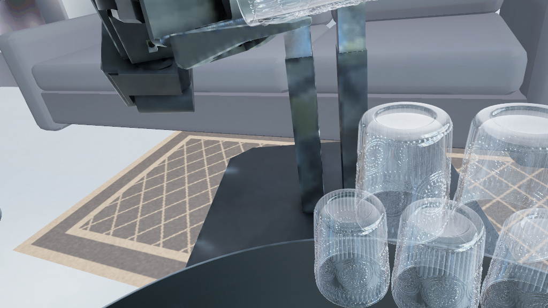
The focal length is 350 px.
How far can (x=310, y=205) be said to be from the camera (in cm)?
78.7

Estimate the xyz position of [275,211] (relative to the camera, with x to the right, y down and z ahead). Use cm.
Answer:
(0.3, 13.3, 81.9)

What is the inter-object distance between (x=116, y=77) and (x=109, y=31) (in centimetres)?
8.6

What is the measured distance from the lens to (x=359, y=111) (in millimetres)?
668

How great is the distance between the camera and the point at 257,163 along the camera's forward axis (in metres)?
1.02

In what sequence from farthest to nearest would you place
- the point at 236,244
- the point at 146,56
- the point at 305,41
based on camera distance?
the point at 236,244 > the point at 305,41 > the point at 146,56

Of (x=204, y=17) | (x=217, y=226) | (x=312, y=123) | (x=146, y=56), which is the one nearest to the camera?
(x=204, y=17)

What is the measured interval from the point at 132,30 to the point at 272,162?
68.3 centimetres

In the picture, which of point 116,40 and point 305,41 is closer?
point 116,40

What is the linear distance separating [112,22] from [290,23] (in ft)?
0.84

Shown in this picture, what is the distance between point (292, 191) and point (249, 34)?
2.363 feet

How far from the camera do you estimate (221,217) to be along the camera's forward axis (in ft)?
2.71

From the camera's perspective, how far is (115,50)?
1.446 feet

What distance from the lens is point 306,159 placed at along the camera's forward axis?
0.73 m

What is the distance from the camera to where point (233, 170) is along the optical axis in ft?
3.32

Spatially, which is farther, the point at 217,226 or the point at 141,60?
the point at 217,226

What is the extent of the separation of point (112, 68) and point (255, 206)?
1.628 feet

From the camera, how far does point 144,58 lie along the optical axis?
16.94 inches

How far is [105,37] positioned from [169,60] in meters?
0.08

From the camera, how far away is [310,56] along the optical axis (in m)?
0.63

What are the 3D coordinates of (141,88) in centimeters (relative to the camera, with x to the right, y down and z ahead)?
(-18.3, -9.0, 48.7)

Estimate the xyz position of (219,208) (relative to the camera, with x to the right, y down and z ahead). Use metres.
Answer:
(-0.133, 0.133, 0.857)

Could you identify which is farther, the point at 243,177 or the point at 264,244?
the point at 243,177
